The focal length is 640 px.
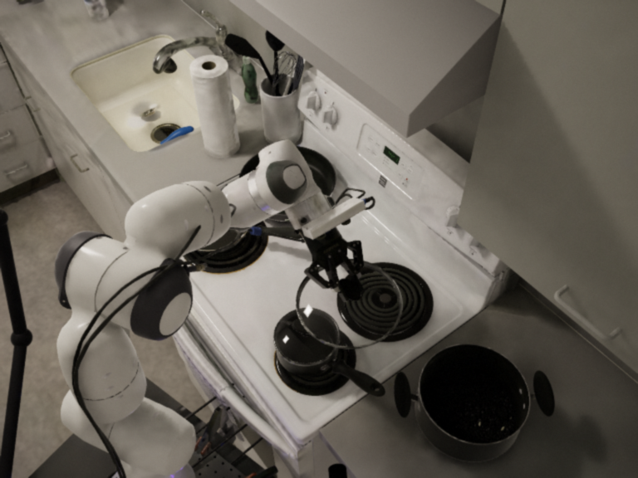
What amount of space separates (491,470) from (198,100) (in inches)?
47.00

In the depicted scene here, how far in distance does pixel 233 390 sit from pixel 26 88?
67.42 inches

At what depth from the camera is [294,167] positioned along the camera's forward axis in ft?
4.099

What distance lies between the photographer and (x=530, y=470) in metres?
1.317

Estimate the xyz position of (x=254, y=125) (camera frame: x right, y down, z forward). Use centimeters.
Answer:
(-20.3, -35.7, 202.5)

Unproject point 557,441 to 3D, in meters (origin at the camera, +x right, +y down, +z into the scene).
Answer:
(0.501, 0.428, 1.355)

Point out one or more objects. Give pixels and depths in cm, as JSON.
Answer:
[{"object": "white paper towel roll", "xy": [216, 67], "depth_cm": 173.9}, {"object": "saucepan", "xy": [363, 382], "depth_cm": 133.4}, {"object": "black pot", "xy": [466, 450], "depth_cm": 127.4}]

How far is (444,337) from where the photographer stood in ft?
4.994

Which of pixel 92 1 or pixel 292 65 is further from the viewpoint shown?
pixel 92 1

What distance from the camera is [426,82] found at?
2.796ft

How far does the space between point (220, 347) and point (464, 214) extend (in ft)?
2.411

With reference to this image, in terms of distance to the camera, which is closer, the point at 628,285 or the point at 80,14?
the point at 628,285

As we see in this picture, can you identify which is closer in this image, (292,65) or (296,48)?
(296,48)

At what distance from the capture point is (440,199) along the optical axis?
1.508 meters

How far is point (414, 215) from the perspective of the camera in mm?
1640

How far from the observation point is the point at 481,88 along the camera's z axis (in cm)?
91.7

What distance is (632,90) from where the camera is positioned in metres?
0.732

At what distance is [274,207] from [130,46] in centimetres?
140.1
